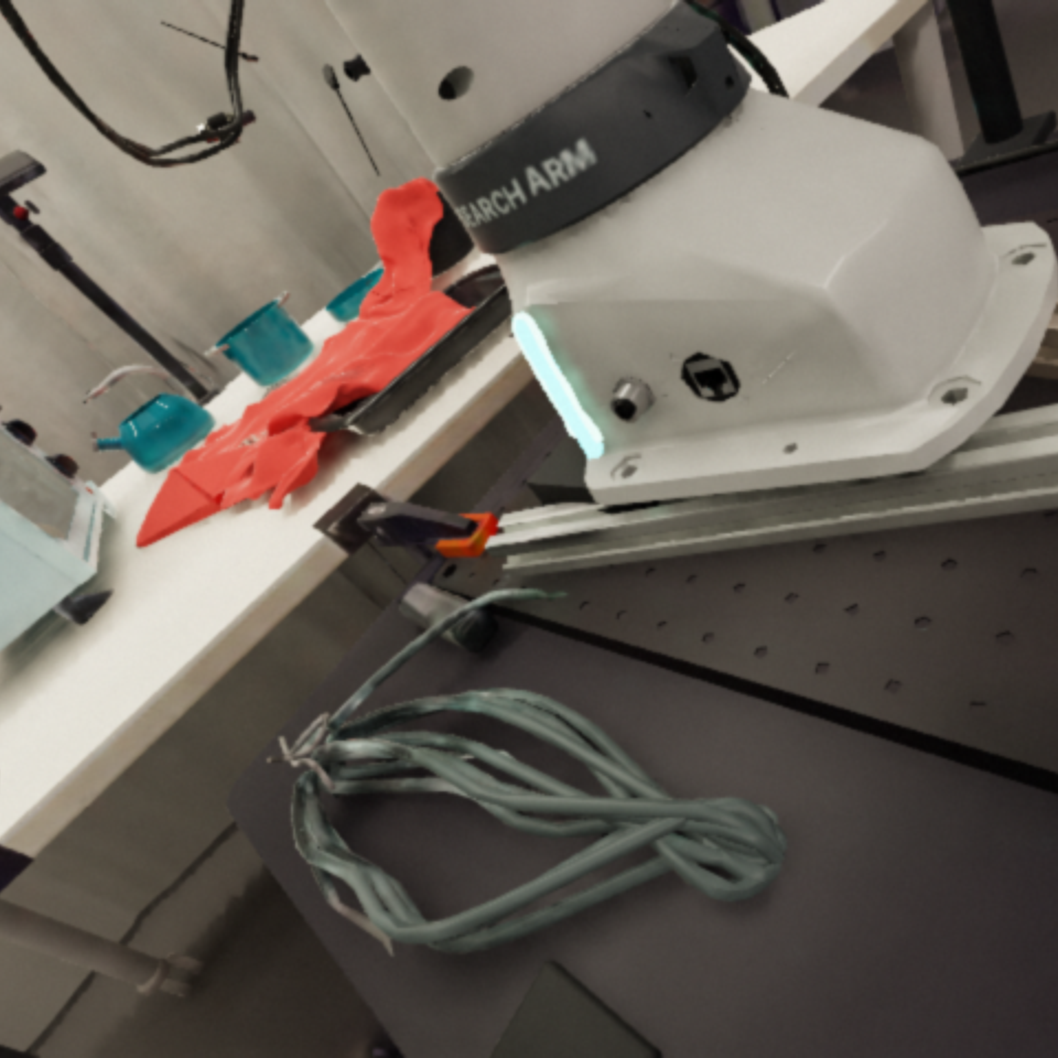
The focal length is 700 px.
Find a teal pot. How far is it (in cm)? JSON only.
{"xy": [258, 349], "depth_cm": 100.0}
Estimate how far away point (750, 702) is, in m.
0.259
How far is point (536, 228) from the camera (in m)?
0.254
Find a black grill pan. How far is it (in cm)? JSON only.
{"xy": [400, 395], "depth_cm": 62.3}
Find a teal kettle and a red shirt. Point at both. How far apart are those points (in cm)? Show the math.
Teal kettle: pixel (159, 426), depth ≈ 98.1 cm
Red shirt: pixel (371, 355), depth ≈ 71.9 cm
Gap across the image ≈ 39.6 cm
Depth gap = 98.1 - 71.9 = 26.2 cm
Straight-line distance = √(gap across the image² + depth gap²) = √(39.6² + 26.2²) = 47.5 cm
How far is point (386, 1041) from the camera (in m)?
1.101
